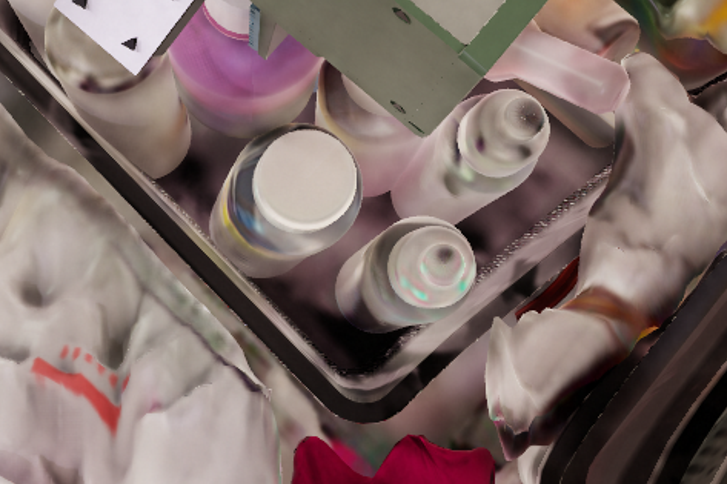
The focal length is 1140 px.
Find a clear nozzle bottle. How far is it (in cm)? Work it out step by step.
Position in the image: (395, 297)
Edges: (393, 224), (415, 323)
Span in pixels = sqrt((415 - 393)**2 + (323 - 224)**2) = 101 px
Actual span ~ 4.3 cm
Distance from the camera = focal length * actual span / span in pixels = 1140 * 4.3 / 101 = 48.5 cm
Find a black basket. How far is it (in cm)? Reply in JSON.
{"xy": [697, 372], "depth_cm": 49.9}
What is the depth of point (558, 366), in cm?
50.2
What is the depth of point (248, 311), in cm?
47.6
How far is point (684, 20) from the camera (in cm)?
51.7
